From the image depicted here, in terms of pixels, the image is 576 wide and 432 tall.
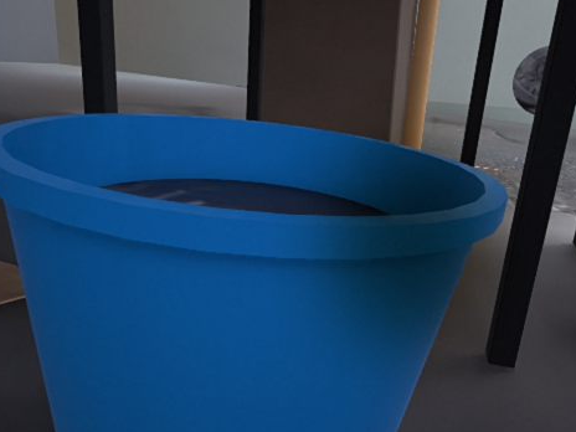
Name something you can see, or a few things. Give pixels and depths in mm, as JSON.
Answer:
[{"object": "blue bucket", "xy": [121, 252], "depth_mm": 214}]

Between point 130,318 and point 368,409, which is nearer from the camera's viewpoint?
point 130,318

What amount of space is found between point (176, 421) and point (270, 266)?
98 millimetres

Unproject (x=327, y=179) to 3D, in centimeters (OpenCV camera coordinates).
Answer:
(3.6, -3.4, 47.7)

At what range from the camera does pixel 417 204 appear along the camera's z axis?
409 mm

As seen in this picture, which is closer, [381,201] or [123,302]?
[123,302]

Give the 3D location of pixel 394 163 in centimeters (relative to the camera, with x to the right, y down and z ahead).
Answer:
(8.9, -4.4, 43.5)

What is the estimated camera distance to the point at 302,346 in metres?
0.231

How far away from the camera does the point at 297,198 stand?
1.480 ft

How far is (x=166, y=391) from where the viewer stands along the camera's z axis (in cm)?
23.9

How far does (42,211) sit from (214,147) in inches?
10.93

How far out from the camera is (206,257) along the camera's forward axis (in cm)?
20.6

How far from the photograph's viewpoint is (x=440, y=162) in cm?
39.1

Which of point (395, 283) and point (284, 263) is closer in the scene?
point (284, 263)

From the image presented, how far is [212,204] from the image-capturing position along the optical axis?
1.322ft

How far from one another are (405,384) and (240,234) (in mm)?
158

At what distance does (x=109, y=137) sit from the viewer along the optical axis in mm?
419

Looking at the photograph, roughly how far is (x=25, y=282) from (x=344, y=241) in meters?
0.183
